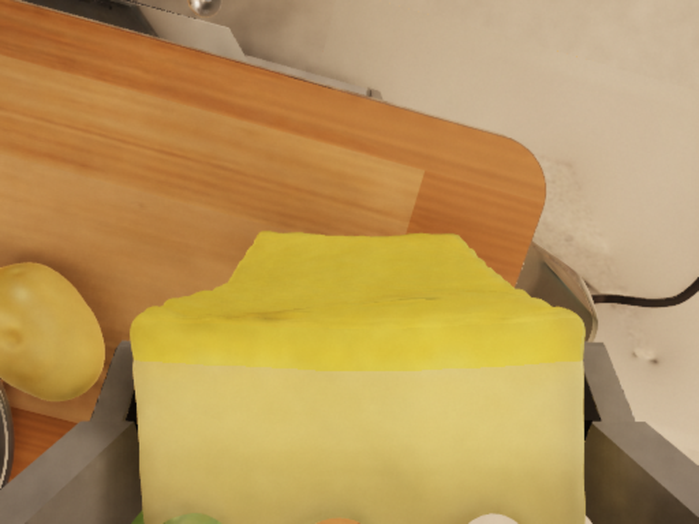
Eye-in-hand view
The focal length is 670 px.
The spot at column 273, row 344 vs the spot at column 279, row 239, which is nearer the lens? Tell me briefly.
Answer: The spot at column 273, row 344 is closest.
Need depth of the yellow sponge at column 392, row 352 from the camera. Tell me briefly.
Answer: Looks like 82 millimetres.
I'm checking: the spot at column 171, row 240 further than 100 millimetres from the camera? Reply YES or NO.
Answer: YES
